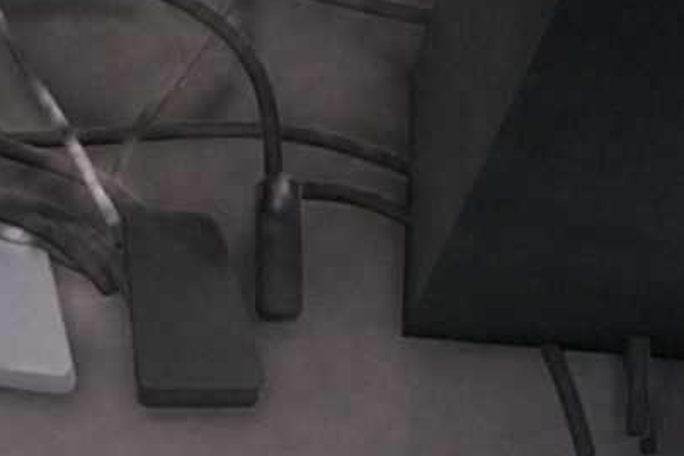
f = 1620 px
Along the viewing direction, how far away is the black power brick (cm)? 72.4cm
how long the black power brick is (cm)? 9.1cm
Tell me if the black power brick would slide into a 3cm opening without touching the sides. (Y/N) N
